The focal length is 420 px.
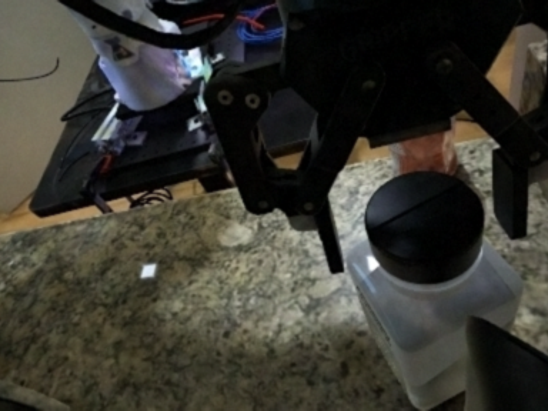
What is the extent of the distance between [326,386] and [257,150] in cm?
23.5

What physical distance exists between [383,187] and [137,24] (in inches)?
5.11

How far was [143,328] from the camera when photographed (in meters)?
0.421

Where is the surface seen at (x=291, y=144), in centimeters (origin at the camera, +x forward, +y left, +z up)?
(69.9, -3.0, 10.1)

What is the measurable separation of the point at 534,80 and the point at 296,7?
0.996 ft

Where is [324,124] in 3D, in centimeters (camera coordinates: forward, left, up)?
(17.9, -2.2, 3.5)

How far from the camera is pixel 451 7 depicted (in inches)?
5.20

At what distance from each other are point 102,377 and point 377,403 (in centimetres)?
25.6

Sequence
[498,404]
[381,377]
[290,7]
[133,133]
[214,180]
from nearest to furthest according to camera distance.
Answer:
[498,404]
[290,7]
[381,377]
[133,133]
[214,180]

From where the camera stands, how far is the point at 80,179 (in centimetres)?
82.6

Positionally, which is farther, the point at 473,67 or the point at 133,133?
the point at 133,133

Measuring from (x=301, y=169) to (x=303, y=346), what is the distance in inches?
8.44

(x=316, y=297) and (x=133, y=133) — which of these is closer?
(x=316, y=297)

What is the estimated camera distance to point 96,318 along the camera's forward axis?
0.449 meters

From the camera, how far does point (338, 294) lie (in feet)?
1.229

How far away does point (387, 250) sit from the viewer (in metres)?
0.184

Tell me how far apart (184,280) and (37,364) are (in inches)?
6.65

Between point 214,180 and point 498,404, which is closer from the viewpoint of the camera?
point 498,404

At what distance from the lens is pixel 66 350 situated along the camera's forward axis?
43.6cm

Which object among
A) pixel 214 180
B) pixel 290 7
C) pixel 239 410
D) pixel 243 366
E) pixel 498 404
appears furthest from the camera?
pixel 214 180

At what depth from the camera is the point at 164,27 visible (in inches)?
30.01

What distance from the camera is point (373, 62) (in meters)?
0.140

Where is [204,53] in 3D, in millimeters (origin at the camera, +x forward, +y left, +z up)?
(861, 140, 309)
